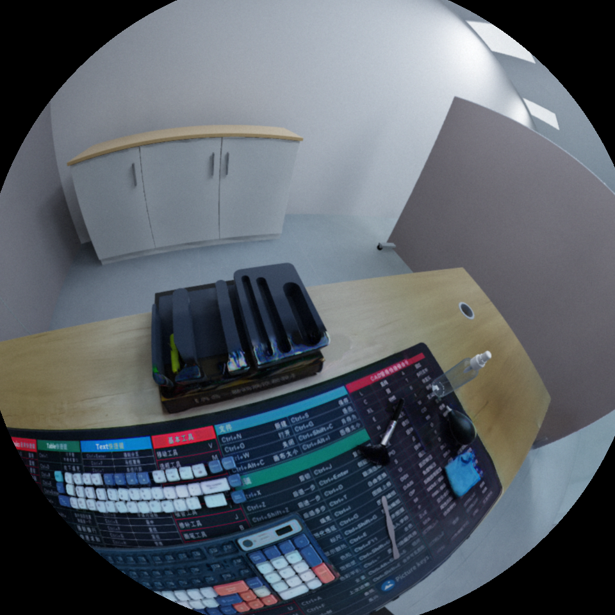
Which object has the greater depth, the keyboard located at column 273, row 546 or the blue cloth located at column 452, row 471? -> blue cloth
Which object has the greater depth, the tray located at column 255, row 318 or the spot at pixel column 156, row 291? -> spot at pixel column 156, row 291
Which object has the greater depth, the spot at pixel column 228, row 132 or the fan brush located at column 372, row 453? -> spot at pixel column 228, row 132
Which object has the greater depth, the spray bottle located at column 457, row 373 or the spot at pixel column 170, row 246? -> spot at pixel column 170, row 246
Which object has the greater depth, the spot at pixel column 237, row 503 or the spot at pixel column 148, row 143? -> spot at pixel column 148, row 143
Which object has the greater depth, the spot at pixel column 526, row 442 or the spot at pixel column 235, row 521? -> spot at pixel column 526, row 442
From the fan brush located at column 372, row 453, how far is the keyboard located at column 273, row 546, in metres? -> 0.19
